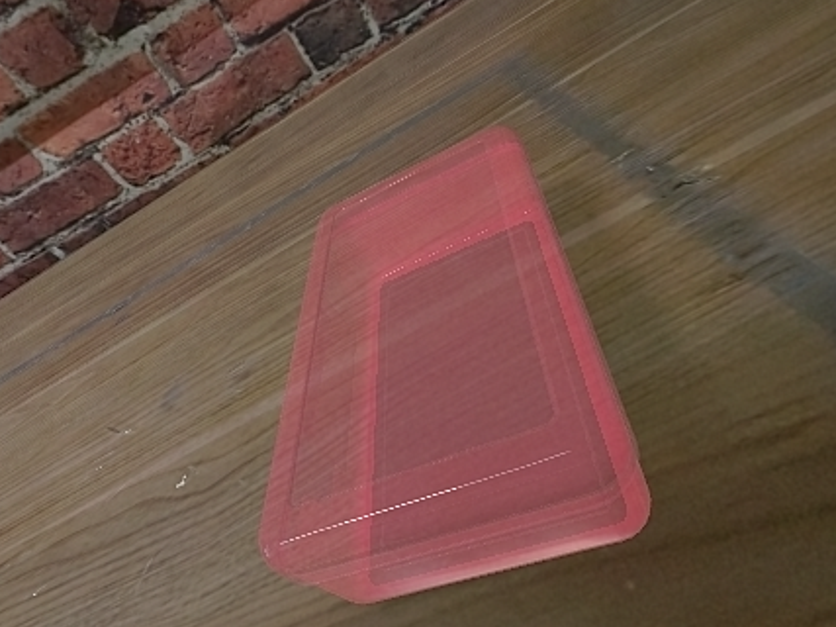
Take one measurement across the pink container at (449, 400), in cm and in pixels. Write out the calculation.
Real size ≈ 11.4 cm
Edges: (276, 439), (590, 321)
Size in pixels = √((590 - 276)² + (439 - 321)²) = 335 px
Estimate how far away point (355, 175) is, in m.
0.45
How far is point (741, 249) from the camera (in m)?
0.22
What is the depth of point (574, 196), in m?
0.29
